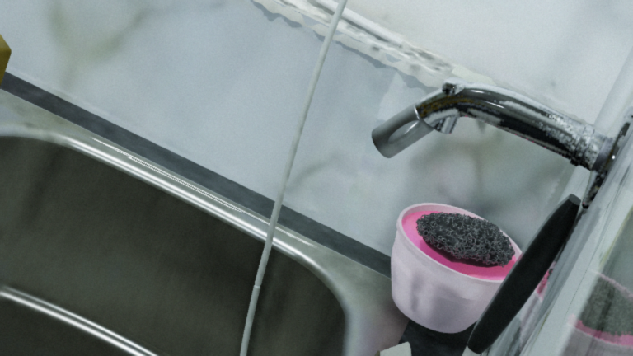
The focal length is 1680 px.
What is the distance between the camera and the white cord @ (293, 147)?
Options: 140 cm | 83 cm
140 cm

Tell me which of the silver sink tap @ (457, 98) and the spot at (70, 258) is more distant from the lens.
Options: the spot at (70, 258) | the silver sink tap @ (457, 98)
the spot at (70, 258)

Find the distance between the spot at (285, 248) and the camera.
Options: 60 cm | 94 cm | 148 cm | 38 cm
148 cm

Checking: how far is the spot at (578, 123) from my camera right now?
Options: 109 cm | 54 cm | 27 cm | 220 cm
109 cm

Camera-to-spot at (47, 336) range?
Options: 153 cm | 322 cm | 677 cm
153 cm

What's the straight distance from the spot at (572, 227) over to the spot at (47, 336)?
Options: 59 cm | 34 cm | 11 cm | 20 cm
59 cm

I need to know which is nearer the camera, the spot at (152, 316) or the spot at (572, 227).
Options: the spot at (572, 227) | the spot at (152, 316)
the spot at (572, 227)

